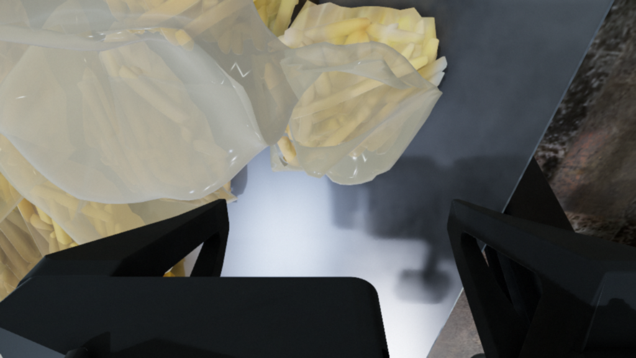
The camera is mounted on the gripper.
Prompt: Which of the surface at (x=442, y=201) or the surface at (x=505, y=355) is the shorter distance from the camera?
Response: The surface at (x=505, y=355)

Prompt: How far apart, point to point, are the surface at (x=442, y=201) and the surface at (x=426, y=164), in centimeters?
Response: 4.0 centimetres

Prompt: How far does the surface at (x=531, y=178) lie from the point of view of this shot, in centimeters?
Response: 72.6 centimetres

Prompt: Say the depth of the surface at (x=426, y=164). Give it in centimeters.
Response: 28.3 centimetres

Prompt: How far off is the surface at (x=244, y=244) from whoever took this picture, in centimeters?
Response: 36.4 centimetres

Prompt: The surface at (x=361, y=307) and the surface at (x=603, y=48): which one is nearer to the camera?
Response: The surface at (x=361, y=307)

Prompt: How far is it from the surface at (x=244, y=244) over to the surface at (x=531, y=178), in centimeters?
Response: 59.9 centimetres

